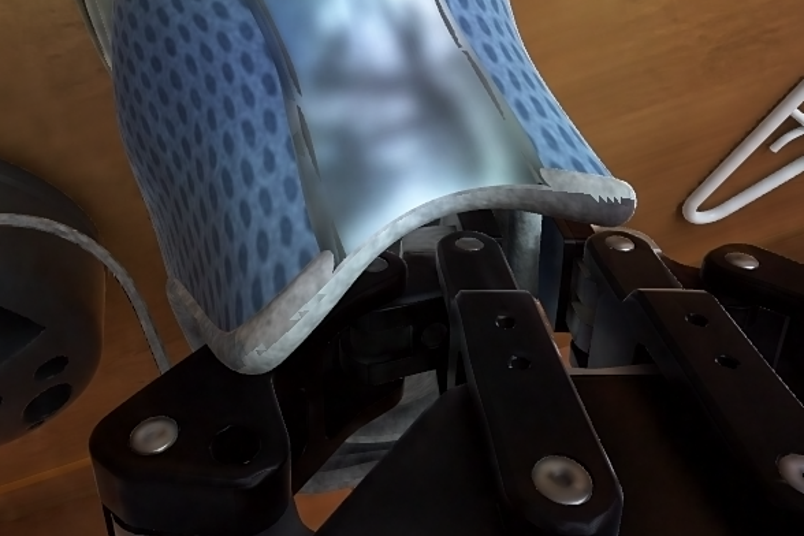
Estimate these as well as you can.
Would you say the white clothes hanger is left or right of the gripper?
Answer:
right
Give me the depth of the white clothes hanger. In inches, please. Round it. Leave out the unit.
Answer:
16
